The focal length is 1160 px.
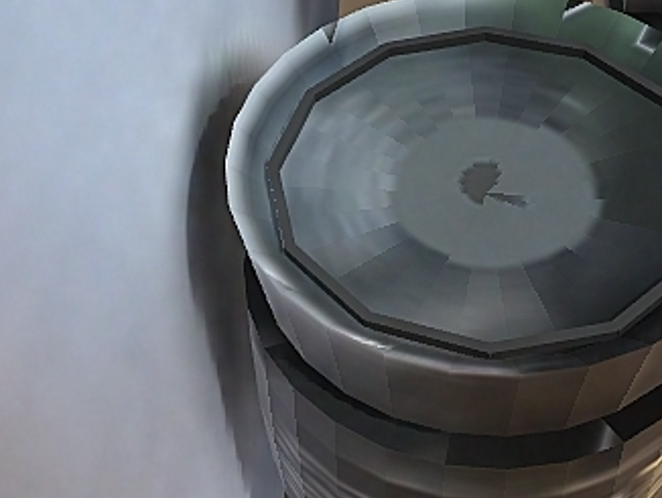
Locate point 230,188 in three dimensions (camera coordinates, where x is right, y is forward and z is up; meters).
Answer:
(-0.013, 0.144, 0.008)

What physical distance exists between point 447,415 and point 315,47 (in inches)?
2.22

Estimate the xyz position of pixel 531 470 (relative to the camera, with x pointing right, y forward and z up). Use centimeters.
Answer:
(2.4, 14.1, -2.6)

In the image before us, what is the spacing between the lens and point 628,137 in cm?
15.4

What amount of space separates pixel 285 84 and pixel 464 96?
25mm

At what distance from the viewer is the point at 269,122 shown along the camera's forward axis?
0.508 feet

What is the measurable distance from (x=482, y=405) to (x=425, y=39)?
0.188 ft

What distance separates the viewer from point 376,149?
0.15 m

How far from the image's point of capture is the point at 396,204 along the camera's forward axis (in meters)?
0.15

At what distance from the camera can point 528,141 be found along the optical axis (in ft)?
0.51

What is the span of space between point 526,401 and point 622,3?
10.1cm

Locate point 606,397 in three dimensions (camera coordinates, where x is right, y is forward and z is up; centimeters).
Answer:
(3.1, 13.5, -1.7)

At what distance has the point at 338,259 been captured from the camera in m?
0.14

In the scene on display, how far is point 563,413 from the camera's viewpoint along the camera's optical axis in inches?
5.32

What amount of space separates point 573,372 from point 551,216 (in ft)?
0.09

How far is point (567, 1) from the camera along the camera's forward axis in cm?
16.4

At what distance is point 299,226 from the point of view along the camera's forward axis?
14.5 centimetres
